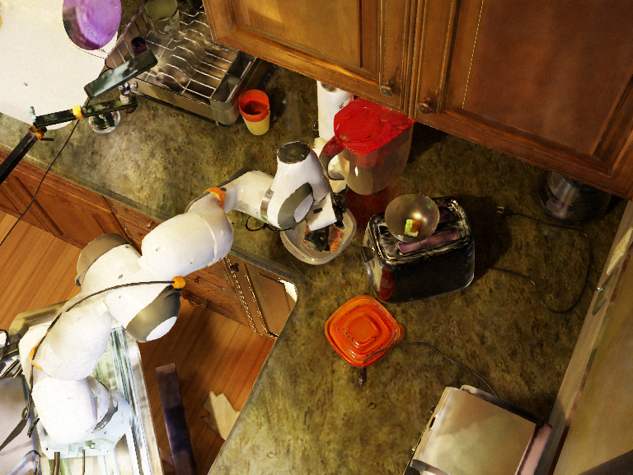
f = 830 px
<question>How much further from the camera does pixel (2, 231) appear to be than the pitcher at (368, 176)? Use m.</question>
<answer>About 1.16 m.</answer>
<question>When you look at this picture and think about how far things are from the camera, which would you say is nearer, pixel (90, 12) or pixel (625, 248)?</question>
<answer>Pixel (625, 248).</answer>
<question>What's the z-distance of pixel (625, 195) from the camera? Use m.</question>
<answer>About 1.52 m.</answer>
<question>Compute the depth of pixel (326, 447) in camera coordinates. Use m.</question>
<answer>About 1.89 m.</answer>
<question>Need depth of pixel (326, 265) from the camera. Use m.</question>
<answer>About 2.06 m.</answer>
